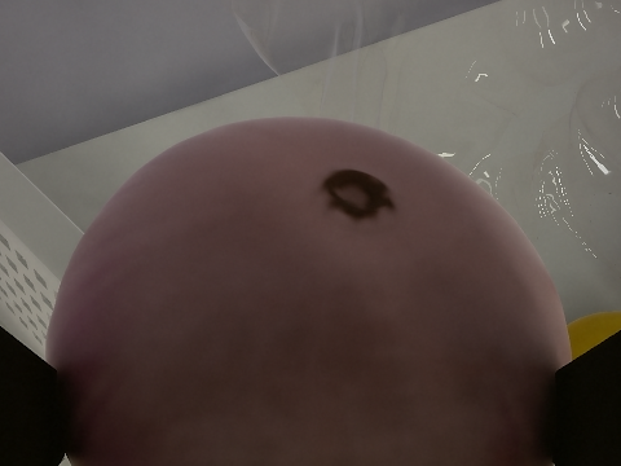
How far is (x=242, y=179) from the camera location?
0.076 m

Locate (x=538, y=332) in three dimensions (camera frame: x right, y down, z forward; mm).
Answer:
(29, 13, 76)

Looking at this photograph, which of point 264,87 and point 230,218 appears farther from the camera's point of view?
point 264,87

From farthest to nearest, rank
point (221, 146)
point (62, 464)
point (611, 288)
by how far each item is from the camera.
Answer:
point (611, 288)
point (62, 464)
point (221, 146)

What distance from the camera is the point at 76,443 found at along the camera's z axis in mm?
69

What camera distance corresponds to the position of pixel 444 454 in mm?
64

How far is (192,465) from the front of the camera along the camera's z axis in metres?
0.061

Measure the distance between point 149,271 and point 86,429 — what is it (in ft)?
0.065

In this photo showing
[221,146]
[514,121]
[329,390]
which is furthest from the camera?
[514,121]

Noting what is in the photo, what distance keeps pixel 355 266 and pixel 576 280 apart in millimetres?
252

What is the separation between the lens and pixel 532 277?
8.1cm

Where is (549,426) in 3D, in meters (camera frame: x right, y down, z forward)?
(0.030, 0.024, 0.074)

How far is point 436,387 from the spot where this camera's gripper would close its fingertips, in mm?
21

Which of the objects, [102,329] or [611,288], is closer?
[102,329]

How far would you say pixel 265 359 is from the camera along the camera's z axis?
0.062 meters

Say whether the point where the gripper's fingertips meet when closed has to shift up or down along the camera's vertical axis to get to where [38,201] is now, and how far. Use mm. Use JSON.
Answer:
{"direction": "up", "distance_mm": 33}

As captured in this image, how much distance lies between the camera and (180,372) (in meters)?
0.062

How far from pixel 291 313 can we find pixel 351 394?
10 mm

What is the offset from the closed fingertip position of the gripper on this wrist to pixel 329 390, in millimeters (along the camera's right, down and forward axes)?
(4, -6, -15)

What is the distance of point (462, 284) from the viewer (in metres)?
0.071

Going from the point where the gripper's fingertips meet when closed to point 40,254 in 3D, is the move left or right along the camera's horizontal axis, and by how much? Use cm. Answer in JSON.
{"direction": "left", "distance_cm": 7.8}

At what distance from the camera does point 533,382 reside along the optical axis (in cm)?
7.2

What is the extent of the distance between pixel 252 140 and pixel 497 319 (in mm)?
41

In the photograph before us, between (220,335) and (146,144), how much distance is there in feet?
0.878

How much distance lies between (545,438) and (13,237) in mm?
158

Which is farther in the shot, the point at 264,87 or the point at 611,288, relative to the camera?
the point at 264,87

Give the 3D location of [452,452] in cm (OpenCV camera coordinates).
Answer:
(1.5, 2.4, 6.4)
